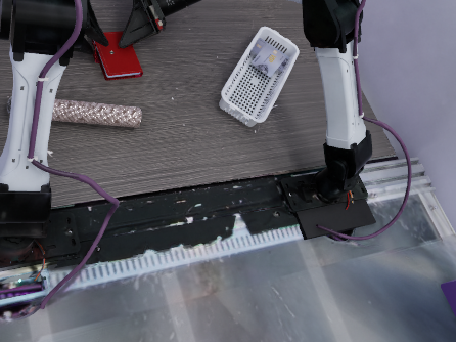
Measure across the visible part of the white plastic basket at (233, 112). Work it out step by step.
Actual size: about 11.0 cm
Edge pixels: (237, 63), (281, 89)
Size in the image = sqrt((281 - 237)^2 + (89 - 63)^2) = 51 px
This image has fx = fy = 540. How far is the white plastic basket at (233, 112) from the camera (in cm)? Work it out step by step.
Depth = focal length * actual size / size in the image = 540 * 11.0 / 51 = 116.5 cm
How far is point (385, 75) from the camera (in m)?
1.330
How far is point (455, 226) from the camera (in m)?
1.189
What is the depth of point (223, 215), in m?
0.976
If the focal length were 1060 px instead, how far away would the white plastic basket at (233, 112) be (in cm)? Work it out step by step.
Depth = focal length * actual size / size in the image = 1060 * 11.0 / 51 = 228.6 cm
